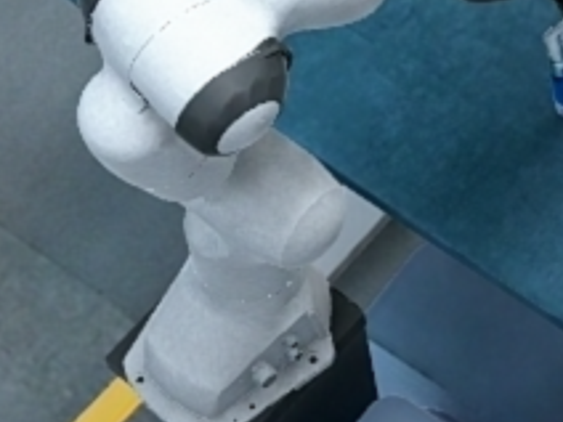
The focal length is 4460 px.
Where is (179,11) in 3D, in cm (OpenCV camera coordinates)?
(-8.8, -17.2, 384.9)

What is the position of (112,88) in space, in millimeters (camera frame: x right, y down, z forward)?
(-148, -107, 3926)

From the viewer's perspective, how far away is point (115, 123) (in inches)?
154.34

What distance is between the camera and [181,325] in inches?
173.52

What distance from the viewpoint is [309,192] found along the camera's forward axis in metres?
4.133

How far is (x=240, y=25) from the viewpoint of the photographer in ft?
12.653

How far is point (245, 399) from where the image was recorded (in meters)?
4.454

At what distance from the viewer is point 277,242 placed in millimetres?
4136

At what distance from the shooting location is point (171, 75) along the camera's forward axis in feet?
12.602

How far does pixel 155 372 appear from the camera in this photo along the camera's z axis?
4449mm

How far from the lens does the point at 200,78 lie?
3.832 metres
